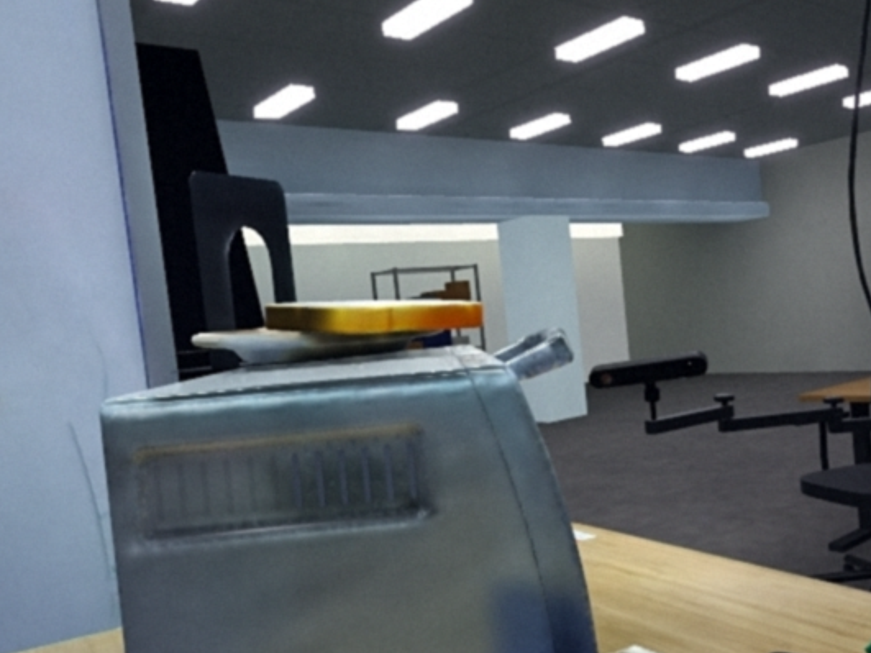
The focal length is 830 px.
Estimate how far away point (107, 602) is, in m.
1.278
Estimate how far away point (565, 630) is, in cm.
41.1
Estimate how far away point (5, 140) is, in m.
1.196
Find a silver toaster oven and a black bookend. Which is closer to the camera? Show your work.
Silver toaster oven: at (420, 584), depth ≈ 40.6 cm
Black bookend: at (240, 200), depth ≈ 68.7 cm
Depths: 40.6 < 68.7
Closer to the camera: silver toaster oven
